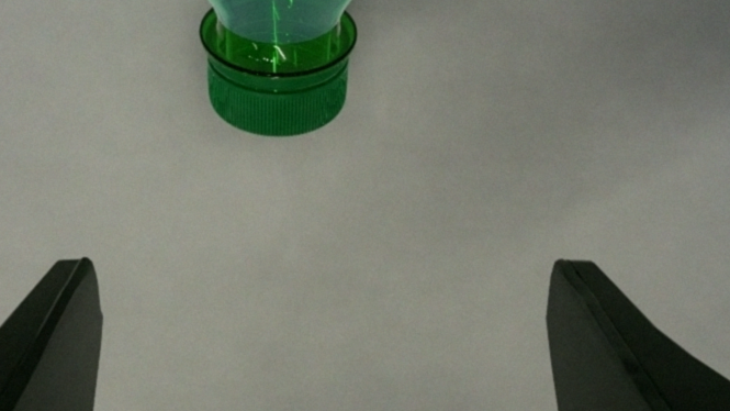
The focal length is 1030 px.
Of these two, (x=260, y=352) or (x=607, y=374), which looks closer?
(x=607, y=374)

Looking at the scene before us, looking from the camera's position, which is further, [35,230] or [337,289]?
[337,289]

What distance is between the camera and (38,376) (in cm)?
13.6

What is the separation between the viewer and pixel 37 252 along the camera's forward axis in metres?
0.290

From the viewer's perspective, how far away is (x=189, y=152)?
270mm

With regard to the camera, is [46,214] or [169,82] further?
[46,214]

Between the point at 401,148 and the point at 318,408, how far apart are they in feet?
0.369

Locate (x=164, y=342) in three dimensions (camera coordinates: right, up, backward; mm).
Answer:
(-62, -43, -320)

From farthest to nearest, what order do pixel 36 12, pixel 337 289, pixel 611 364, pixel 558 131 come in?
pixel 337 289
pixel 558 131
pixel 36 12
pixel 611 364

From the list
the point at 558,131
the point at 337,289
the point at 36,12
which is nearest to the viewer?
the point at 36,12

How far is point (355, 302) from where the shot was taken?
31.4 cm

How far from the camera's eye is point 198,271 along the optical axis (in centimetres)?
30.0

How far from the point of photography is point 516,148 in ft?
0.916

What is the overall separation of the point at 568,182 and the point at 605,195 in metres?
0.012

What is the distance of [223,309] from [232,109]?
114 mm

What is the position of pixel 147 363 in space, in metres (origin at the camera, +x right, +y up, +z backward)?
(-0.069, -0.050, -0.326)

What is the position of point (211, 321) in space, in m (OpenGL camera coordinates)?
(-0.047, -0.035, -0.315)

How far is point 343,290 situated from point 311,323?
0.017m

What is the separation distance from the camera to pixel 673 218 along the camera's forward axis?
11.86 inches

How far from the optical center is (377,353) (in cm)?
33.1

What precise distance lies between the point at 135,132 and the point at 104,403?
114 mm

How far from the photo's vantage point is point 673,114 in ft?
0.905

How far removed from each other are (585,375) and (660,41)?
129 millimetres
